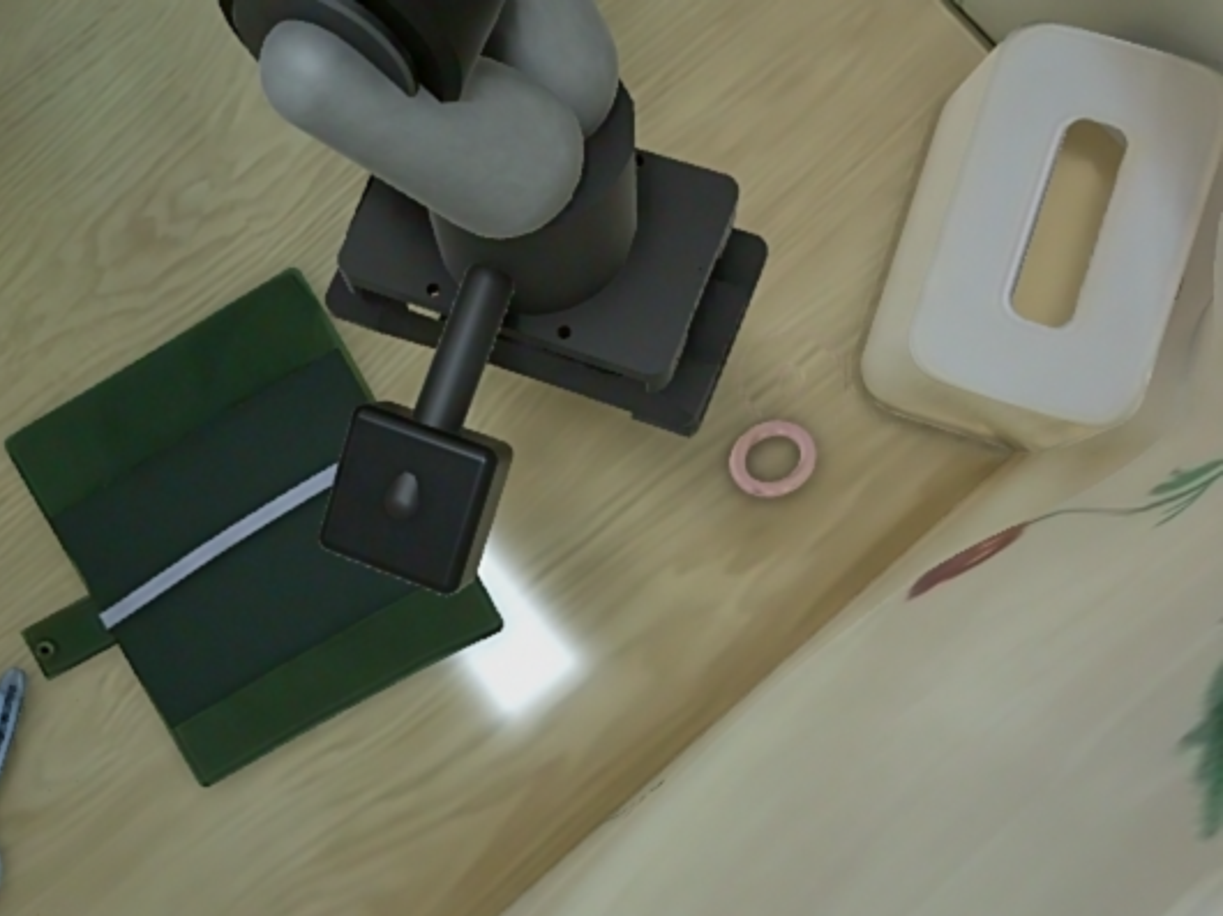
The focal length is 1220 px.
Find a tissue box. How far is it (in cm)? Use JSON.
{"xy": [917, 354], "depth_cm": 57.8}
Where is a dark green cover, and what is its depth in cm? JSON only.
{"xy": [261, 398], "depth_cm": 67.7}
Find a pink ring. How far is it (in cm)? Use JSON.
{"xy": [811, 455], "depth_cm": 65.3}
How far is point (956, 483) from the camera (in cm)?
65.6
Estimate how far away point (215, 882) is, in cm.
67.2
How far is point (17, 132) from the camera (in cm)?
69.4
